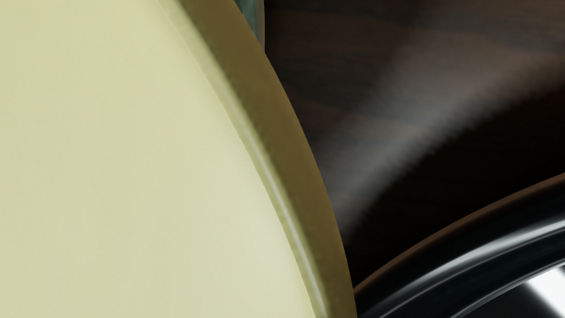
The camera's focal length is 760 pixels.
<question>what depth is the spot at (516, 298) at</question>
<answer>0.156m</answer>
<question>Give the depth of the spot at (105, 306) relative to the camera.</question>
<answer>0.119m</answer>
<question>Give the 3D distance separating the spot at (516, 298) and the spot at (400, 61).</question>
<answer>0.056m</answer>
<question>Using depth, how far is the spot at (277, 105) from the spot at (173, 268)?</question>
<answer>0.043m</answer>
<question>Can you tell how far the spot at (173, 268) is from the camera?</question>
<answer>0.109m</answer>
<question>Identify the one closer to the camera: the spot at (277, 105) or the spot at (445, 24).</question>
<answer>the spot at (277, 105)</answer>
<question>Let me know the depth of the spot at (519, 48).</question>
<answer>0.134m</answer>
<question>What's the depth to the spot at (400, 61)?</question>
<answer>0.146m</answer>
